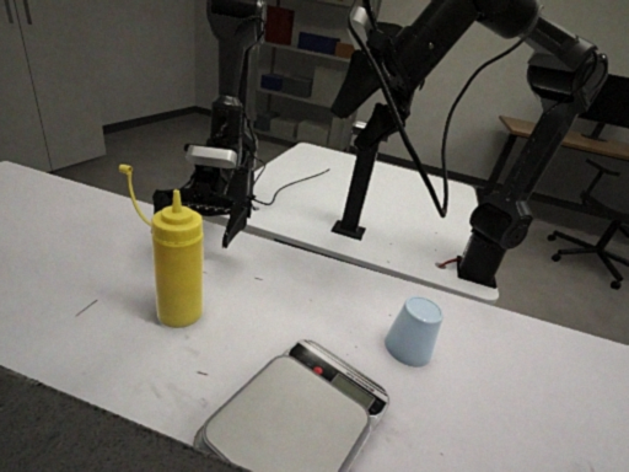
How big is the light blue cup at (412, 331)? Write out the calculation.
Physical size ≈ 10.0 cm
Edges: (403, 363), (422, 297)
Size in pixels = √((422 − 403)² + (363 − 297)²) = 69 px
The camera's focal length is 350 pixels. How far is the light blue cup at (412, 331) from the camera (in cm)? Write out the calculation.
Distance = focal length × physical size / size in pixels = 350 × 10.0 / 69 = 50.7 cm
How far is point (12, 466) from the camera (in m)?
0.256
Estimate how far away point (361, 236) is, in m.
0.826
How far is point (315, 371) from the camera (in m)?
0.458
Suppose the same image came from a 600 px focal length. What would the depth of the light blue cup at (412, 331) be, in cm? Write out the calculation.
Distance = focal length × physical size / size in pixels = 600 × 10.0 / 69 = 87.0 cm
